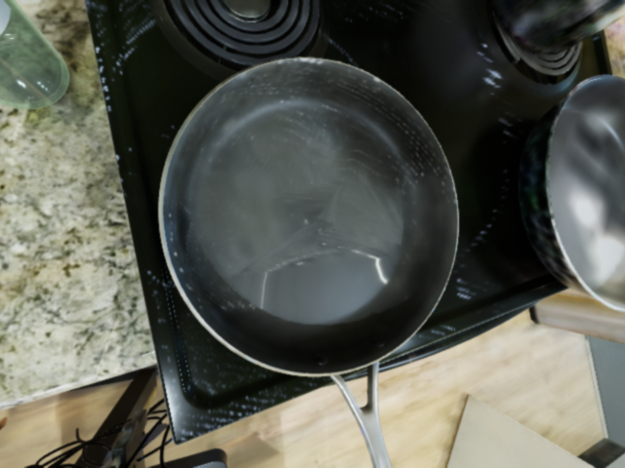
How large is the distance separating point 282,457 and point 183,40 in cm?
158.7

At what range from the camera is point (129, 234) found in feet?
0.802

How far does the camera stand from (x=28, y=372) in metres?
0.208

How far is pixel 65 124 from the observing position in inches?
9.04

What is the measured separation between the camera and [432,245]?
10.97 inches

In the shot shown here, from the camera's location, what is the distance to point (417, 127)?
25.9 cm

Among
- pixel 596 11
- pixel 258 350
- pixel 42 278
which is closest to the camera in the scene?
pixel 258 350

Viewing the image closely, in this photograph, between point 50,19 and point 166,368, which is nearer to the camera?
point 166,368

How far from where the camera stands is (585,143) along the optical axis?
41.9 centimetres

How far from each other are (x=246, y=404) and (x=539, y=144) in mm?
445

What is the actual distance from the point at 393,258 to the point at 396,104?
15.8cm

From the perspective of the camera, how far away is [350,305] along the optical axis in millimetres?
261

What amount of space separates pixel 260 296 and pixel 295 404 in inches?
49.82

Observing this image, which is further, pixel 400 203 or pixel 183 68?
pixel 400 203

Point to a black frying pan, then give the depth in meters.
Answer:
[348, 191], 0.267 meters

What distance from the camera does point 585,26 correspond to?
34.3 cm

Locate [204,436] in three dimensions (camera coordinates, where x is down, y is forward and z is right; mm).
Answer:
(906, 1064, -488)

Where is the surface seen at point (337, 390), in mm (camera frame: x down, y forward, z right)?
(817, 1305, 120)
